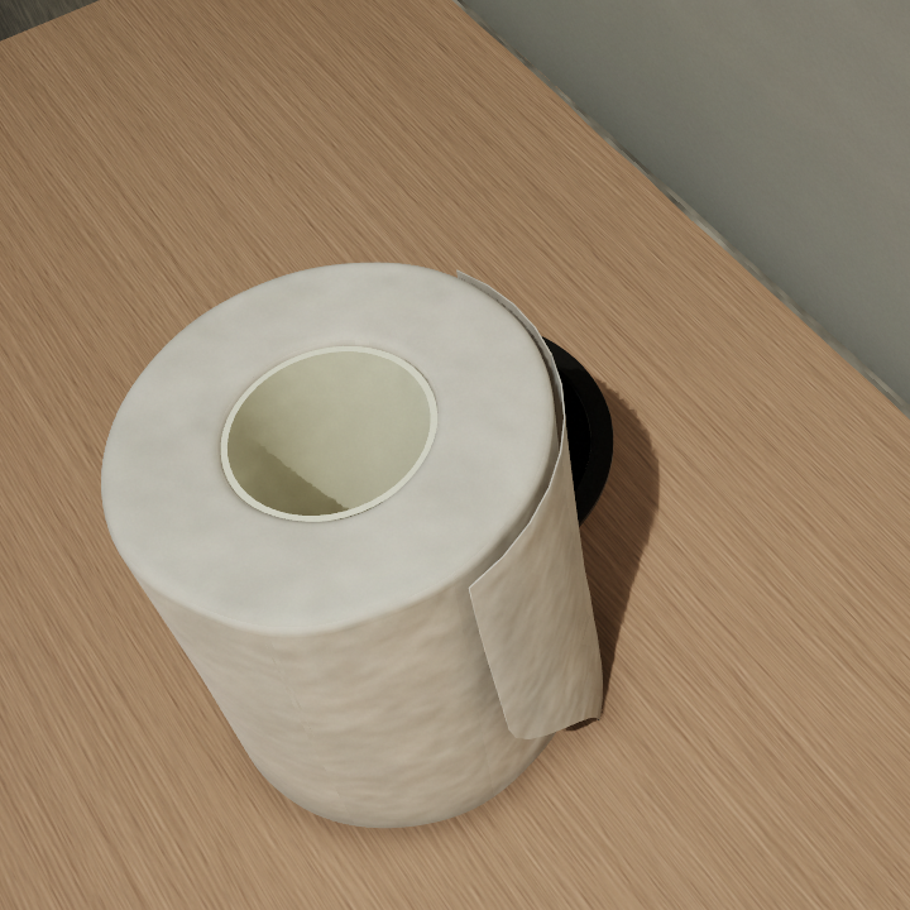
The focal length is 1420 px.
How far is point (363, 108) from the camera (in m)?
0.45
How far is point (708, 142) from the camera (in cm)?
39.0
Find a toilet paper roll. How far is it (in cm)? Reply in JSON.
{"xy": [427, 492], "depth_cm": 24.0}
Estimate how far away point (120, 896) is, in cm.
30.1
